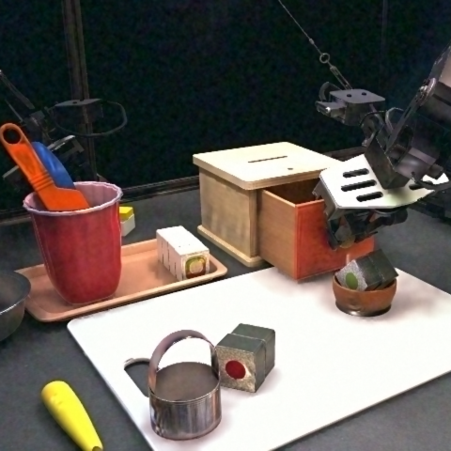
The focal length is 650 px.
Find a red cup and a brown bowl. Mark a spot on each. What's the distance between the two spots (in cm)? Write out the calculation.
Red cup: at (90, 241), depth ~ 65.8 cm
Brown bowl: at (344, 303), depth ~ 66.6 cm
Offset in the image plane ~ 26.6 cm
Depth offset = 66.6 - 65.8 = 0.8 cm
Total distance = sqrt(offset in the image plane**2 + depth offset**2) = sqrt(26.6**2 + 0.8**2) = 26.6 cm
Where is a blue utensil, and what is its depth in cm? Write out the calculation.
Location: (50, 165)
Opposite edges: (39, 142), (67, 188)
Size in pixels = sqrt((67 - 39)**2 + (188 - 142)**2) = 54 px
Actual size ~ 5.7 cm
Depth = focal length * actual size / size in pixels = 650 * 5.7 / 54 = 68.6 cm
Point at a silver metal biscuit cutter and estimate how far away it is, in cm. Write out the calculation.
Location: (171, 420)
Opposite edges: (182, 329), (186, 440)
Size in pixels = sqrt((186 - 182)**2 + (440 - 329)**2) = 111 px
Actual size ~ 8.1 cm
Depth = focal length * actual size / size in pixels = 650 * 8.1 / 111 = 47.4 cm
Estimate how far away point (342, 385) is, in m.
0.55
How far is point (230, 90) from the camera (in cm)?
110.7
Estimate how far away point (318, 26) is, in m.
1.18
